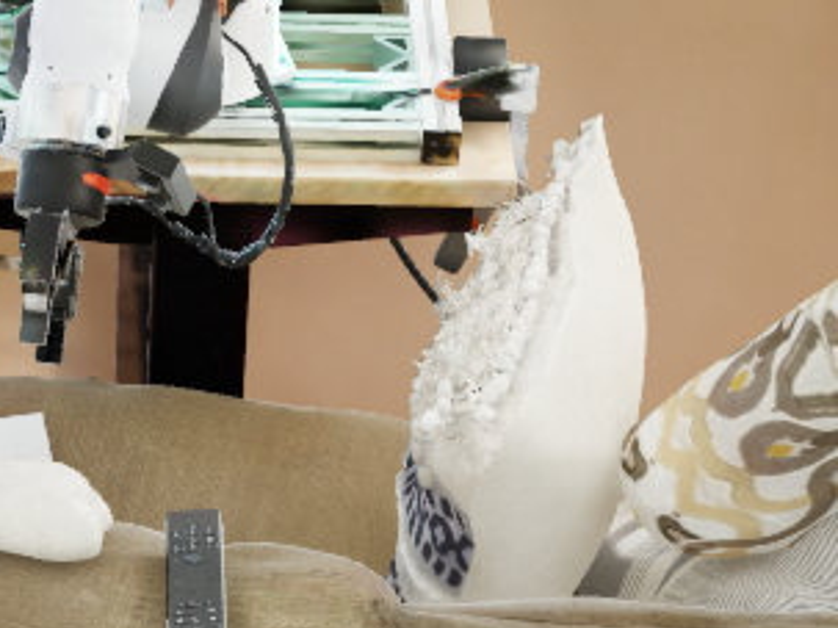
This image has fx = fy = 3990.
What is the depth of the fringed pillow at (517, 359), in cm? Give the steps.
Physical span ≈ 19.6 cm
Endpoints: (429, 347), (644, 378)
Span in pixels = √((644 - 429)² + (378 - 347)²) = 217 px
Depth = focal length · physical span / span in pixels = 3990 · 19.6 / 217 = 360.4 cm
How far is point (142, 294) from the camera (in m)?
4.92
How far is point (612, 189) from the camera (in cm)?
362.3
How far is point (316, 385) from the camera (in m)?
4.93
